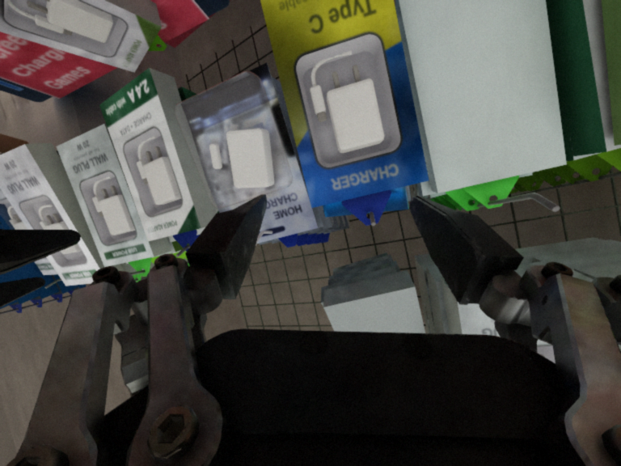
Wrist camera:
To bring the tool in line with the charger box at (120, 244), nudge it left.
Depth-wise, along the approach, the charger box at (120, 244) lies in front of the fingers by 12.2 cm.
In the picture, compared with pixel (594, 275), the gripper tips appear higher.
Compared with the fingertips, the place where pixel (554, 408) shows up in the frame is lower.
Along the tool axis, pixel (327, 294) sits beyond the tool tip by 7.0 cm.
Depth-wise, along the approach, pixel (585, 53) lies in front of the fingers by 7.8 cm.
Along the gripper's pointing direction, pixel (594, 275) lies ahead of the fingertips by 2.6 cm.
